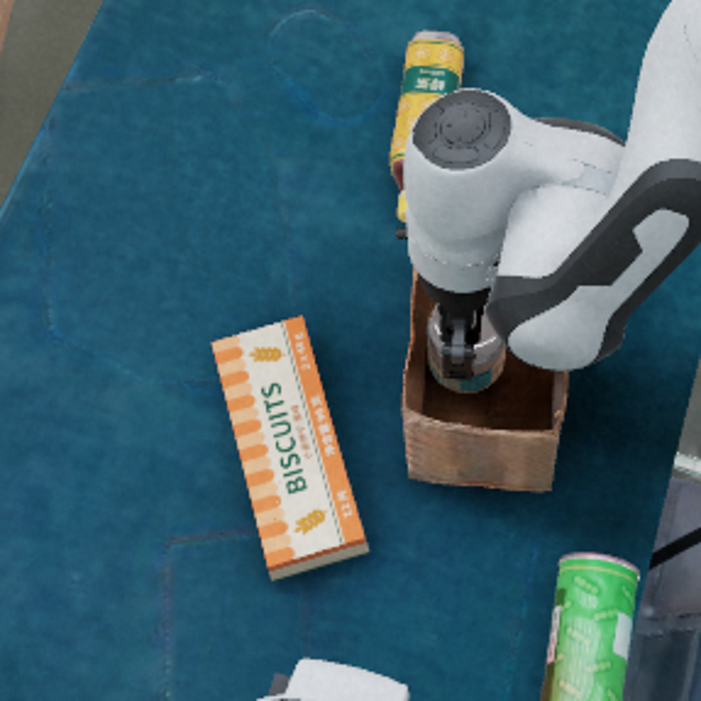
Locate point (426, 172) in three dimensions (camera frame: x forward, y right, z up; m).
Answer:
(1.130, 0.053, 0.125)

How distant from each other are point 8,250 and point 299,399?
1.128ft

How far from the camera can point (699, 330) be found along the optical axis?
1.50m

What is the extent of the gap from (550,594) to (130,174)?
1.926 ft

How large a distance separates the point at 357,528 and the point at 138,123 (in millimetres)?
502

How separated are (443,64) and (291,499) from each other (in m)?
0.46

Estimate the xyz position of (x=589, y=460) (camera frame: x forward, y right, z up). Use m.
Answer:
(1.458, 0.216, -0.100)

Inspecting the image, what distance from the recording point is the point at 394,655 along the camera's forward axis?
139.9 centimetres

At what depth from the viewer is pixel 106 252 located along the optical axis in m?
1.58

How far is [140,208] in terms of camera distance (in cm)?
159.9

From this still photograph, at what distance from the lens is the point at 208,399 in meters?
1.51

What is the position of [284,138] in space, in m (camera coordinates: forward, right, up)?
(1.623, -0.067, 0.214)

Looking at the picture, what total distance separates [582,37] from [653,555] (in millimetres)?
548

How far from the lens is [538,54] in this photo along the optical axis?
1.65 metres

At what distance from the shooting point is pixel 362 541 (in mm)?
1403

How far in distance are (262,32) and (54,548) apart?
0.57m

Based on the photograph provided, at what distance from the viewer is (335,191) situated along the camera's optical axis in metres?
1.59

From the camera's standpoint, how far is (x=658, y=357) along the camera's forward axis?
1495 mm
